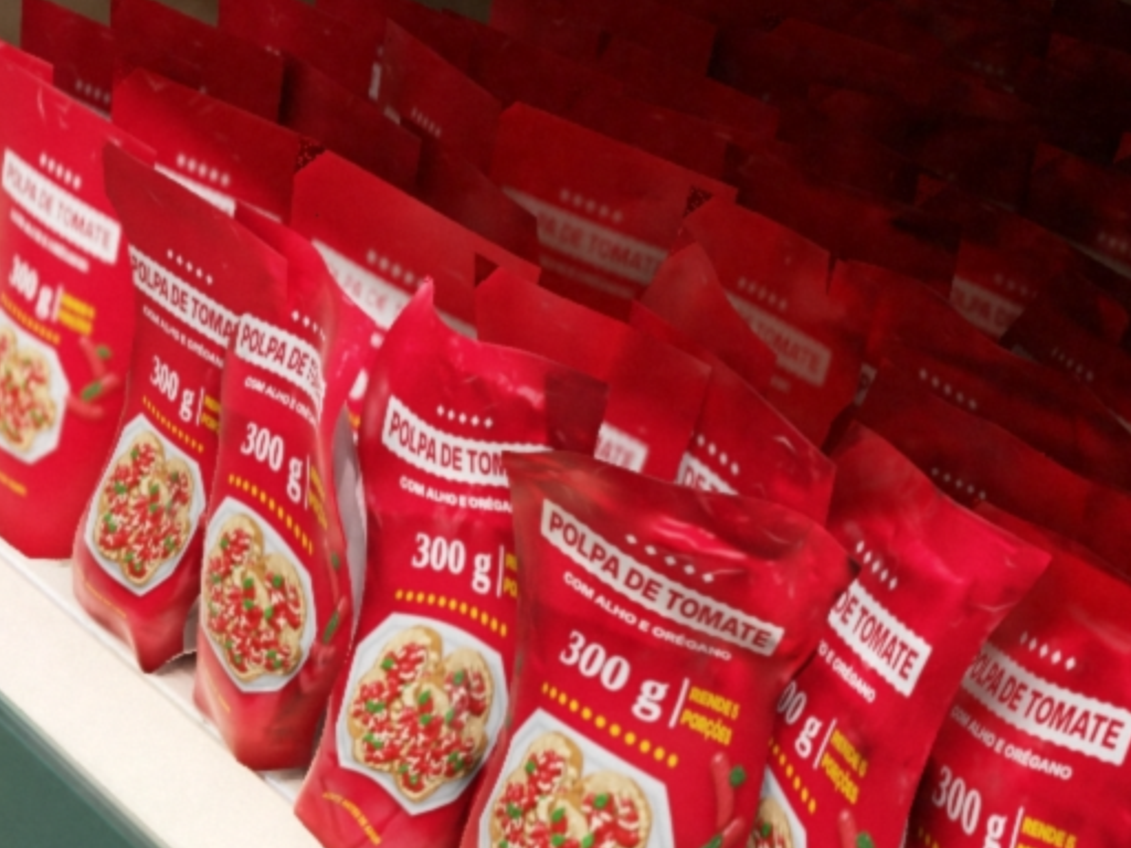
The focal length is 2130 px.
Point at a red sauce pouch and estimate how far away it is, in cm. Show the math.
Position in the image: (127, 504)
Edge pixels: (163, 664), (196, 194)
Span in the image = √((196 - 163)² + (664 - 194)²) = 471 px
Actual span ≈ 16.6 cm
Depth = focal length × actual span / span in the image = 2130 × 16.6 / 471 = 75.1 cm
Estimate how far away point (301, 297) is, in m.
0.673
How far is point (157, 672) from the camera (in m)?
0.755
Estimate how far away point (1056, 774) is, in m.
0.547
